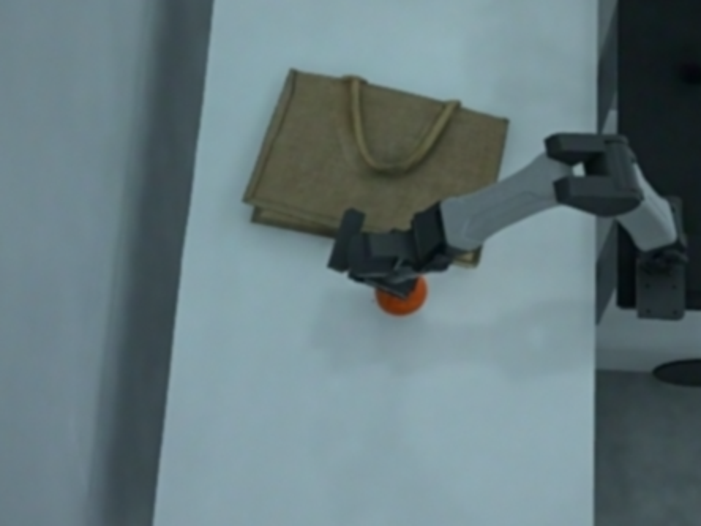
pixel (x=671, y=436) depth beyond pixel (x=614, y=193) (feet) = 3.7
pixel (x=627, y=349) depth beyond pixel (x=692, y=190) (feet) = 1.7
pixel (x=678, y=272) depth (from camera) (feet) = 7.0
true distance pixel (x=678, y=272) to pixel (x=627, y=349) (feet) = 2.1
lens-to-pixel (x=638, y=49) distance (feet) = 7.6
